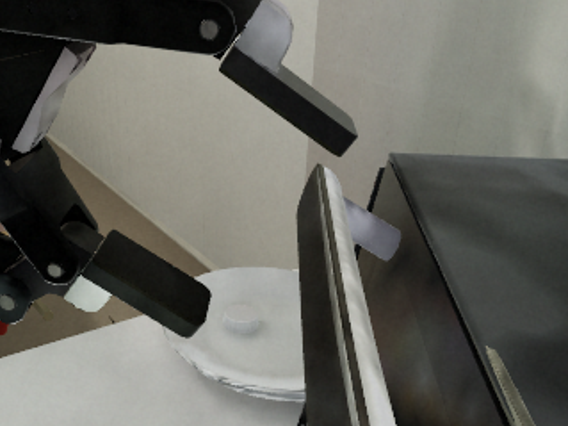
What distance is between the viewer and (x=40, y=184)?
6.57 inches

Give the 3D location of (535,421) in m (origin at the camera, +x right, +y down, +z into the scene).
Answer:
(0.052, 0.044, 0.139)

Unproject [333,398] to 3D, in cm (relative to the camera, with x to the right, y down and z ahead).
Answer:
(1.0, 4.0, 13.8)

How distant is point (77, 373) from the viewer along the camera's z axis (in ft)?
1.452

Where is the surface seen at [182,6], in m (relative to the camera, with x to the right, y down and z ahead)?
(-0.023, -0.046, 0.140)

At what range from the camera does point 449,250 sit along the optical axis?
0.209 metres

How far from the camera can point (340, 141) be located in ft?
0.511

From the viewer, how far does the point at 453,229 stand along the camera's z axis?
0.733 feet

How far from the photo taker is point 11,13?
0.445 feet

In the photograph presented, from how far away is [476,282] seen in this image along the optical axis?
19.1cm

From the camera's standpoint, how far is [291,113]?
0.153m

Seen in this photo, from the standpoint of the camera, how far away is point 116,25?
139mm
